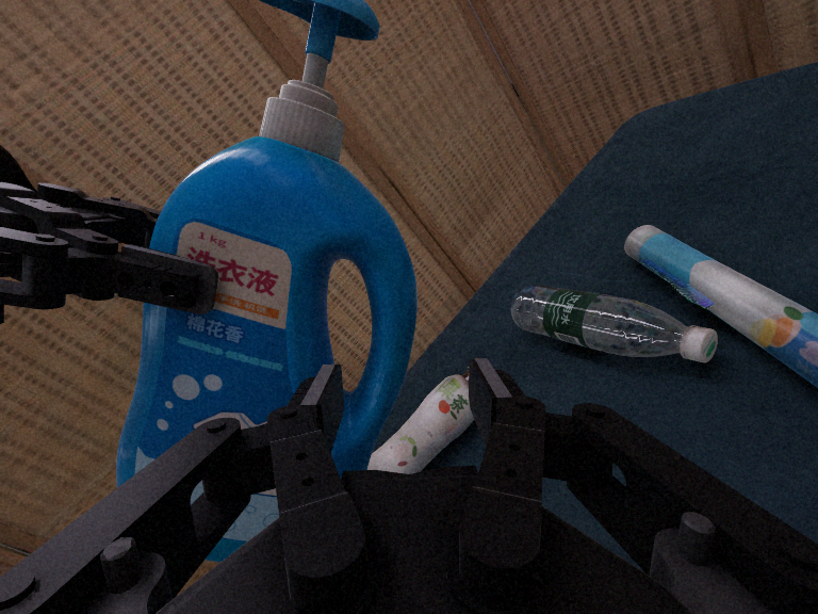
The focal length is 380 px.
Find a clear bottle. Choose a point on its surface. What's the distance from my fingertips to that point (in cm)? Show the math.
Where the fingertips would meet: at (405, 387), depth ≈ 15.4 cm
Clear bottle: at (537, 316), depth ≈ 47.7 cm
Ahead = object depth - fingertip depth = 47.7 - 15.4 = 32.3 cm
Right of the fingertips ≈ 16.3 cm
Down from the fingertips ≈ -2.1 cm
Distance = √(ahead² + right² + down²) = √(32.3² + 16.3² + (-2.1)²) = 36.2 cm
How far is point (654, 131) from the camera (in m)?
0.70
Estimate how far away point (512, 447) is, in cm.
8.4
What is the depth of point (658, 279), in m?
0.47
